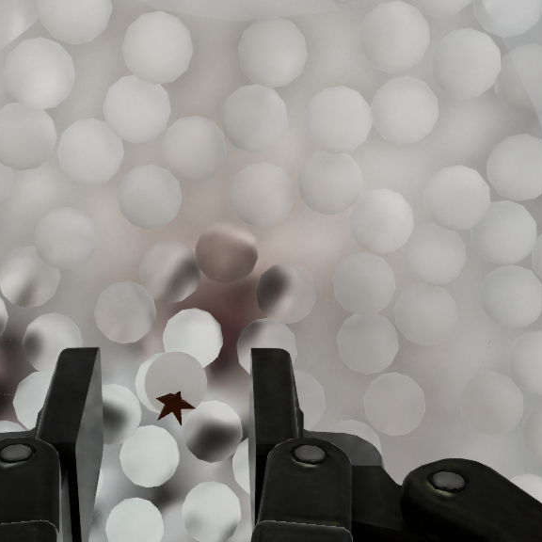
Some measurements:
| fingertip-to-pixel (361, 23) displacement | right by 3.5cm; up by 6.4cm; forward by 2.6cm |
| pixel (422, 33) z distance from camera | 17.3cm |
| pixel (422, 33) alignment move from the gripper axis | right by 4.4cm; up by 6.4cm |
| forward distance from the jaw tips along the gripper's pointing direction to pixel (142, 267) | 1.9cm |
